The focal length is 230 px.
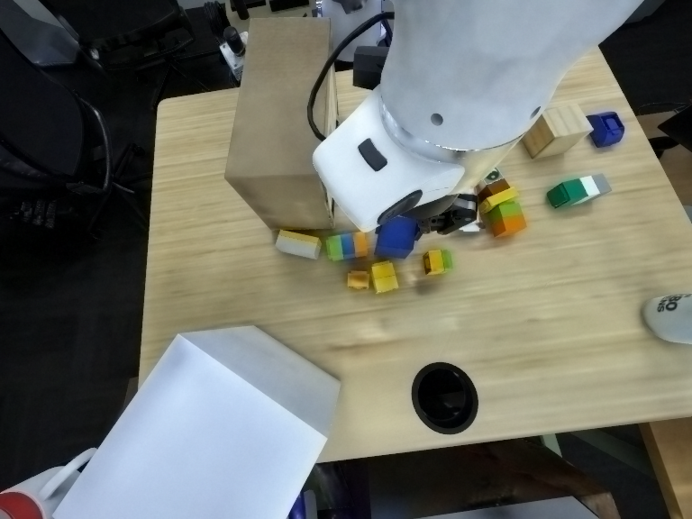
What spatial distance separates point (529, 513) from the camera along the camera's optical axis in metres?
0.482

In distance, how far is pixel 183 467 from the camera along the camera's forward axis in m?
0.189

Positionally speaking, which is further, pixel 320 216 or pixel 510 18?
pixel 320 216

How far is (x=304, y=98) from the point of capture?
0.270 meters

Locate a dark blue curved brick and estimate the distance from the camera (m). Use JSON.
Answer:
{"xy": [601, 134], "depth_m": 0.399}

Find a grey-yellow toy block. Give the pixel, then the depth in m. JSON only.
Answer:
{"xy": [293, 240], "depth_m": 0.366}

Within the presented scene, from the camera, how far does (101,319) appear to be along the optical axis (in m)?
1.343

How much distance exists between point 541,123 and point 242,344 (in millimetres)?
554

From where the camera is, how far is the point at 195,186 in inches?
17.12

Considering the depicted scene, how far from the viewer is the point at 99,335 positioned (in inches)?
52.04

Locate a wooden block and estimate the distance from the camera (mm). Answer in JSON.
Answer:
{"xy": [556, 123], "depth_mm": 369}

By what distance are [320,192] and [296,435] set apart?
0.242m

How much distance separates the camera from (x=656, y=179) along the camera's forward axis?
39.4 cm

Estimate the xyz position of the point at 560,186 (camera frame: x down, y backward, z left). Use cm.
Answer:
(-11.5, -36.8, -34.0)

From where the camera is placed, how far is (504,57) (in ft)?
0.249

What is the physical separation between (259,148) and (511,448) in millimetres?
1006

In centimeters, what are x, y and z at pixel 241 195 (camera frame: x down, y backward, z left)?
(-7.9, -28.7, 12.9)

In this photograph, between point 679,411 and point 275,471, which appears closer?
point 275,471

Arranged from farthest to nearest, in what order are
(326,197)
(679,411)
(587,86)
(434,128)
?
(587,86) > (679,411) > (326,197) > (434,128)

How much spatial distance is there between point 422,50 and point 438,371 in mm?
1362

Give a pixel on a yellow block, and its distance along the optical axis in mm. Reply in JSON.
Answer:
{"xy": [389, 281], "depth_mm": 344}
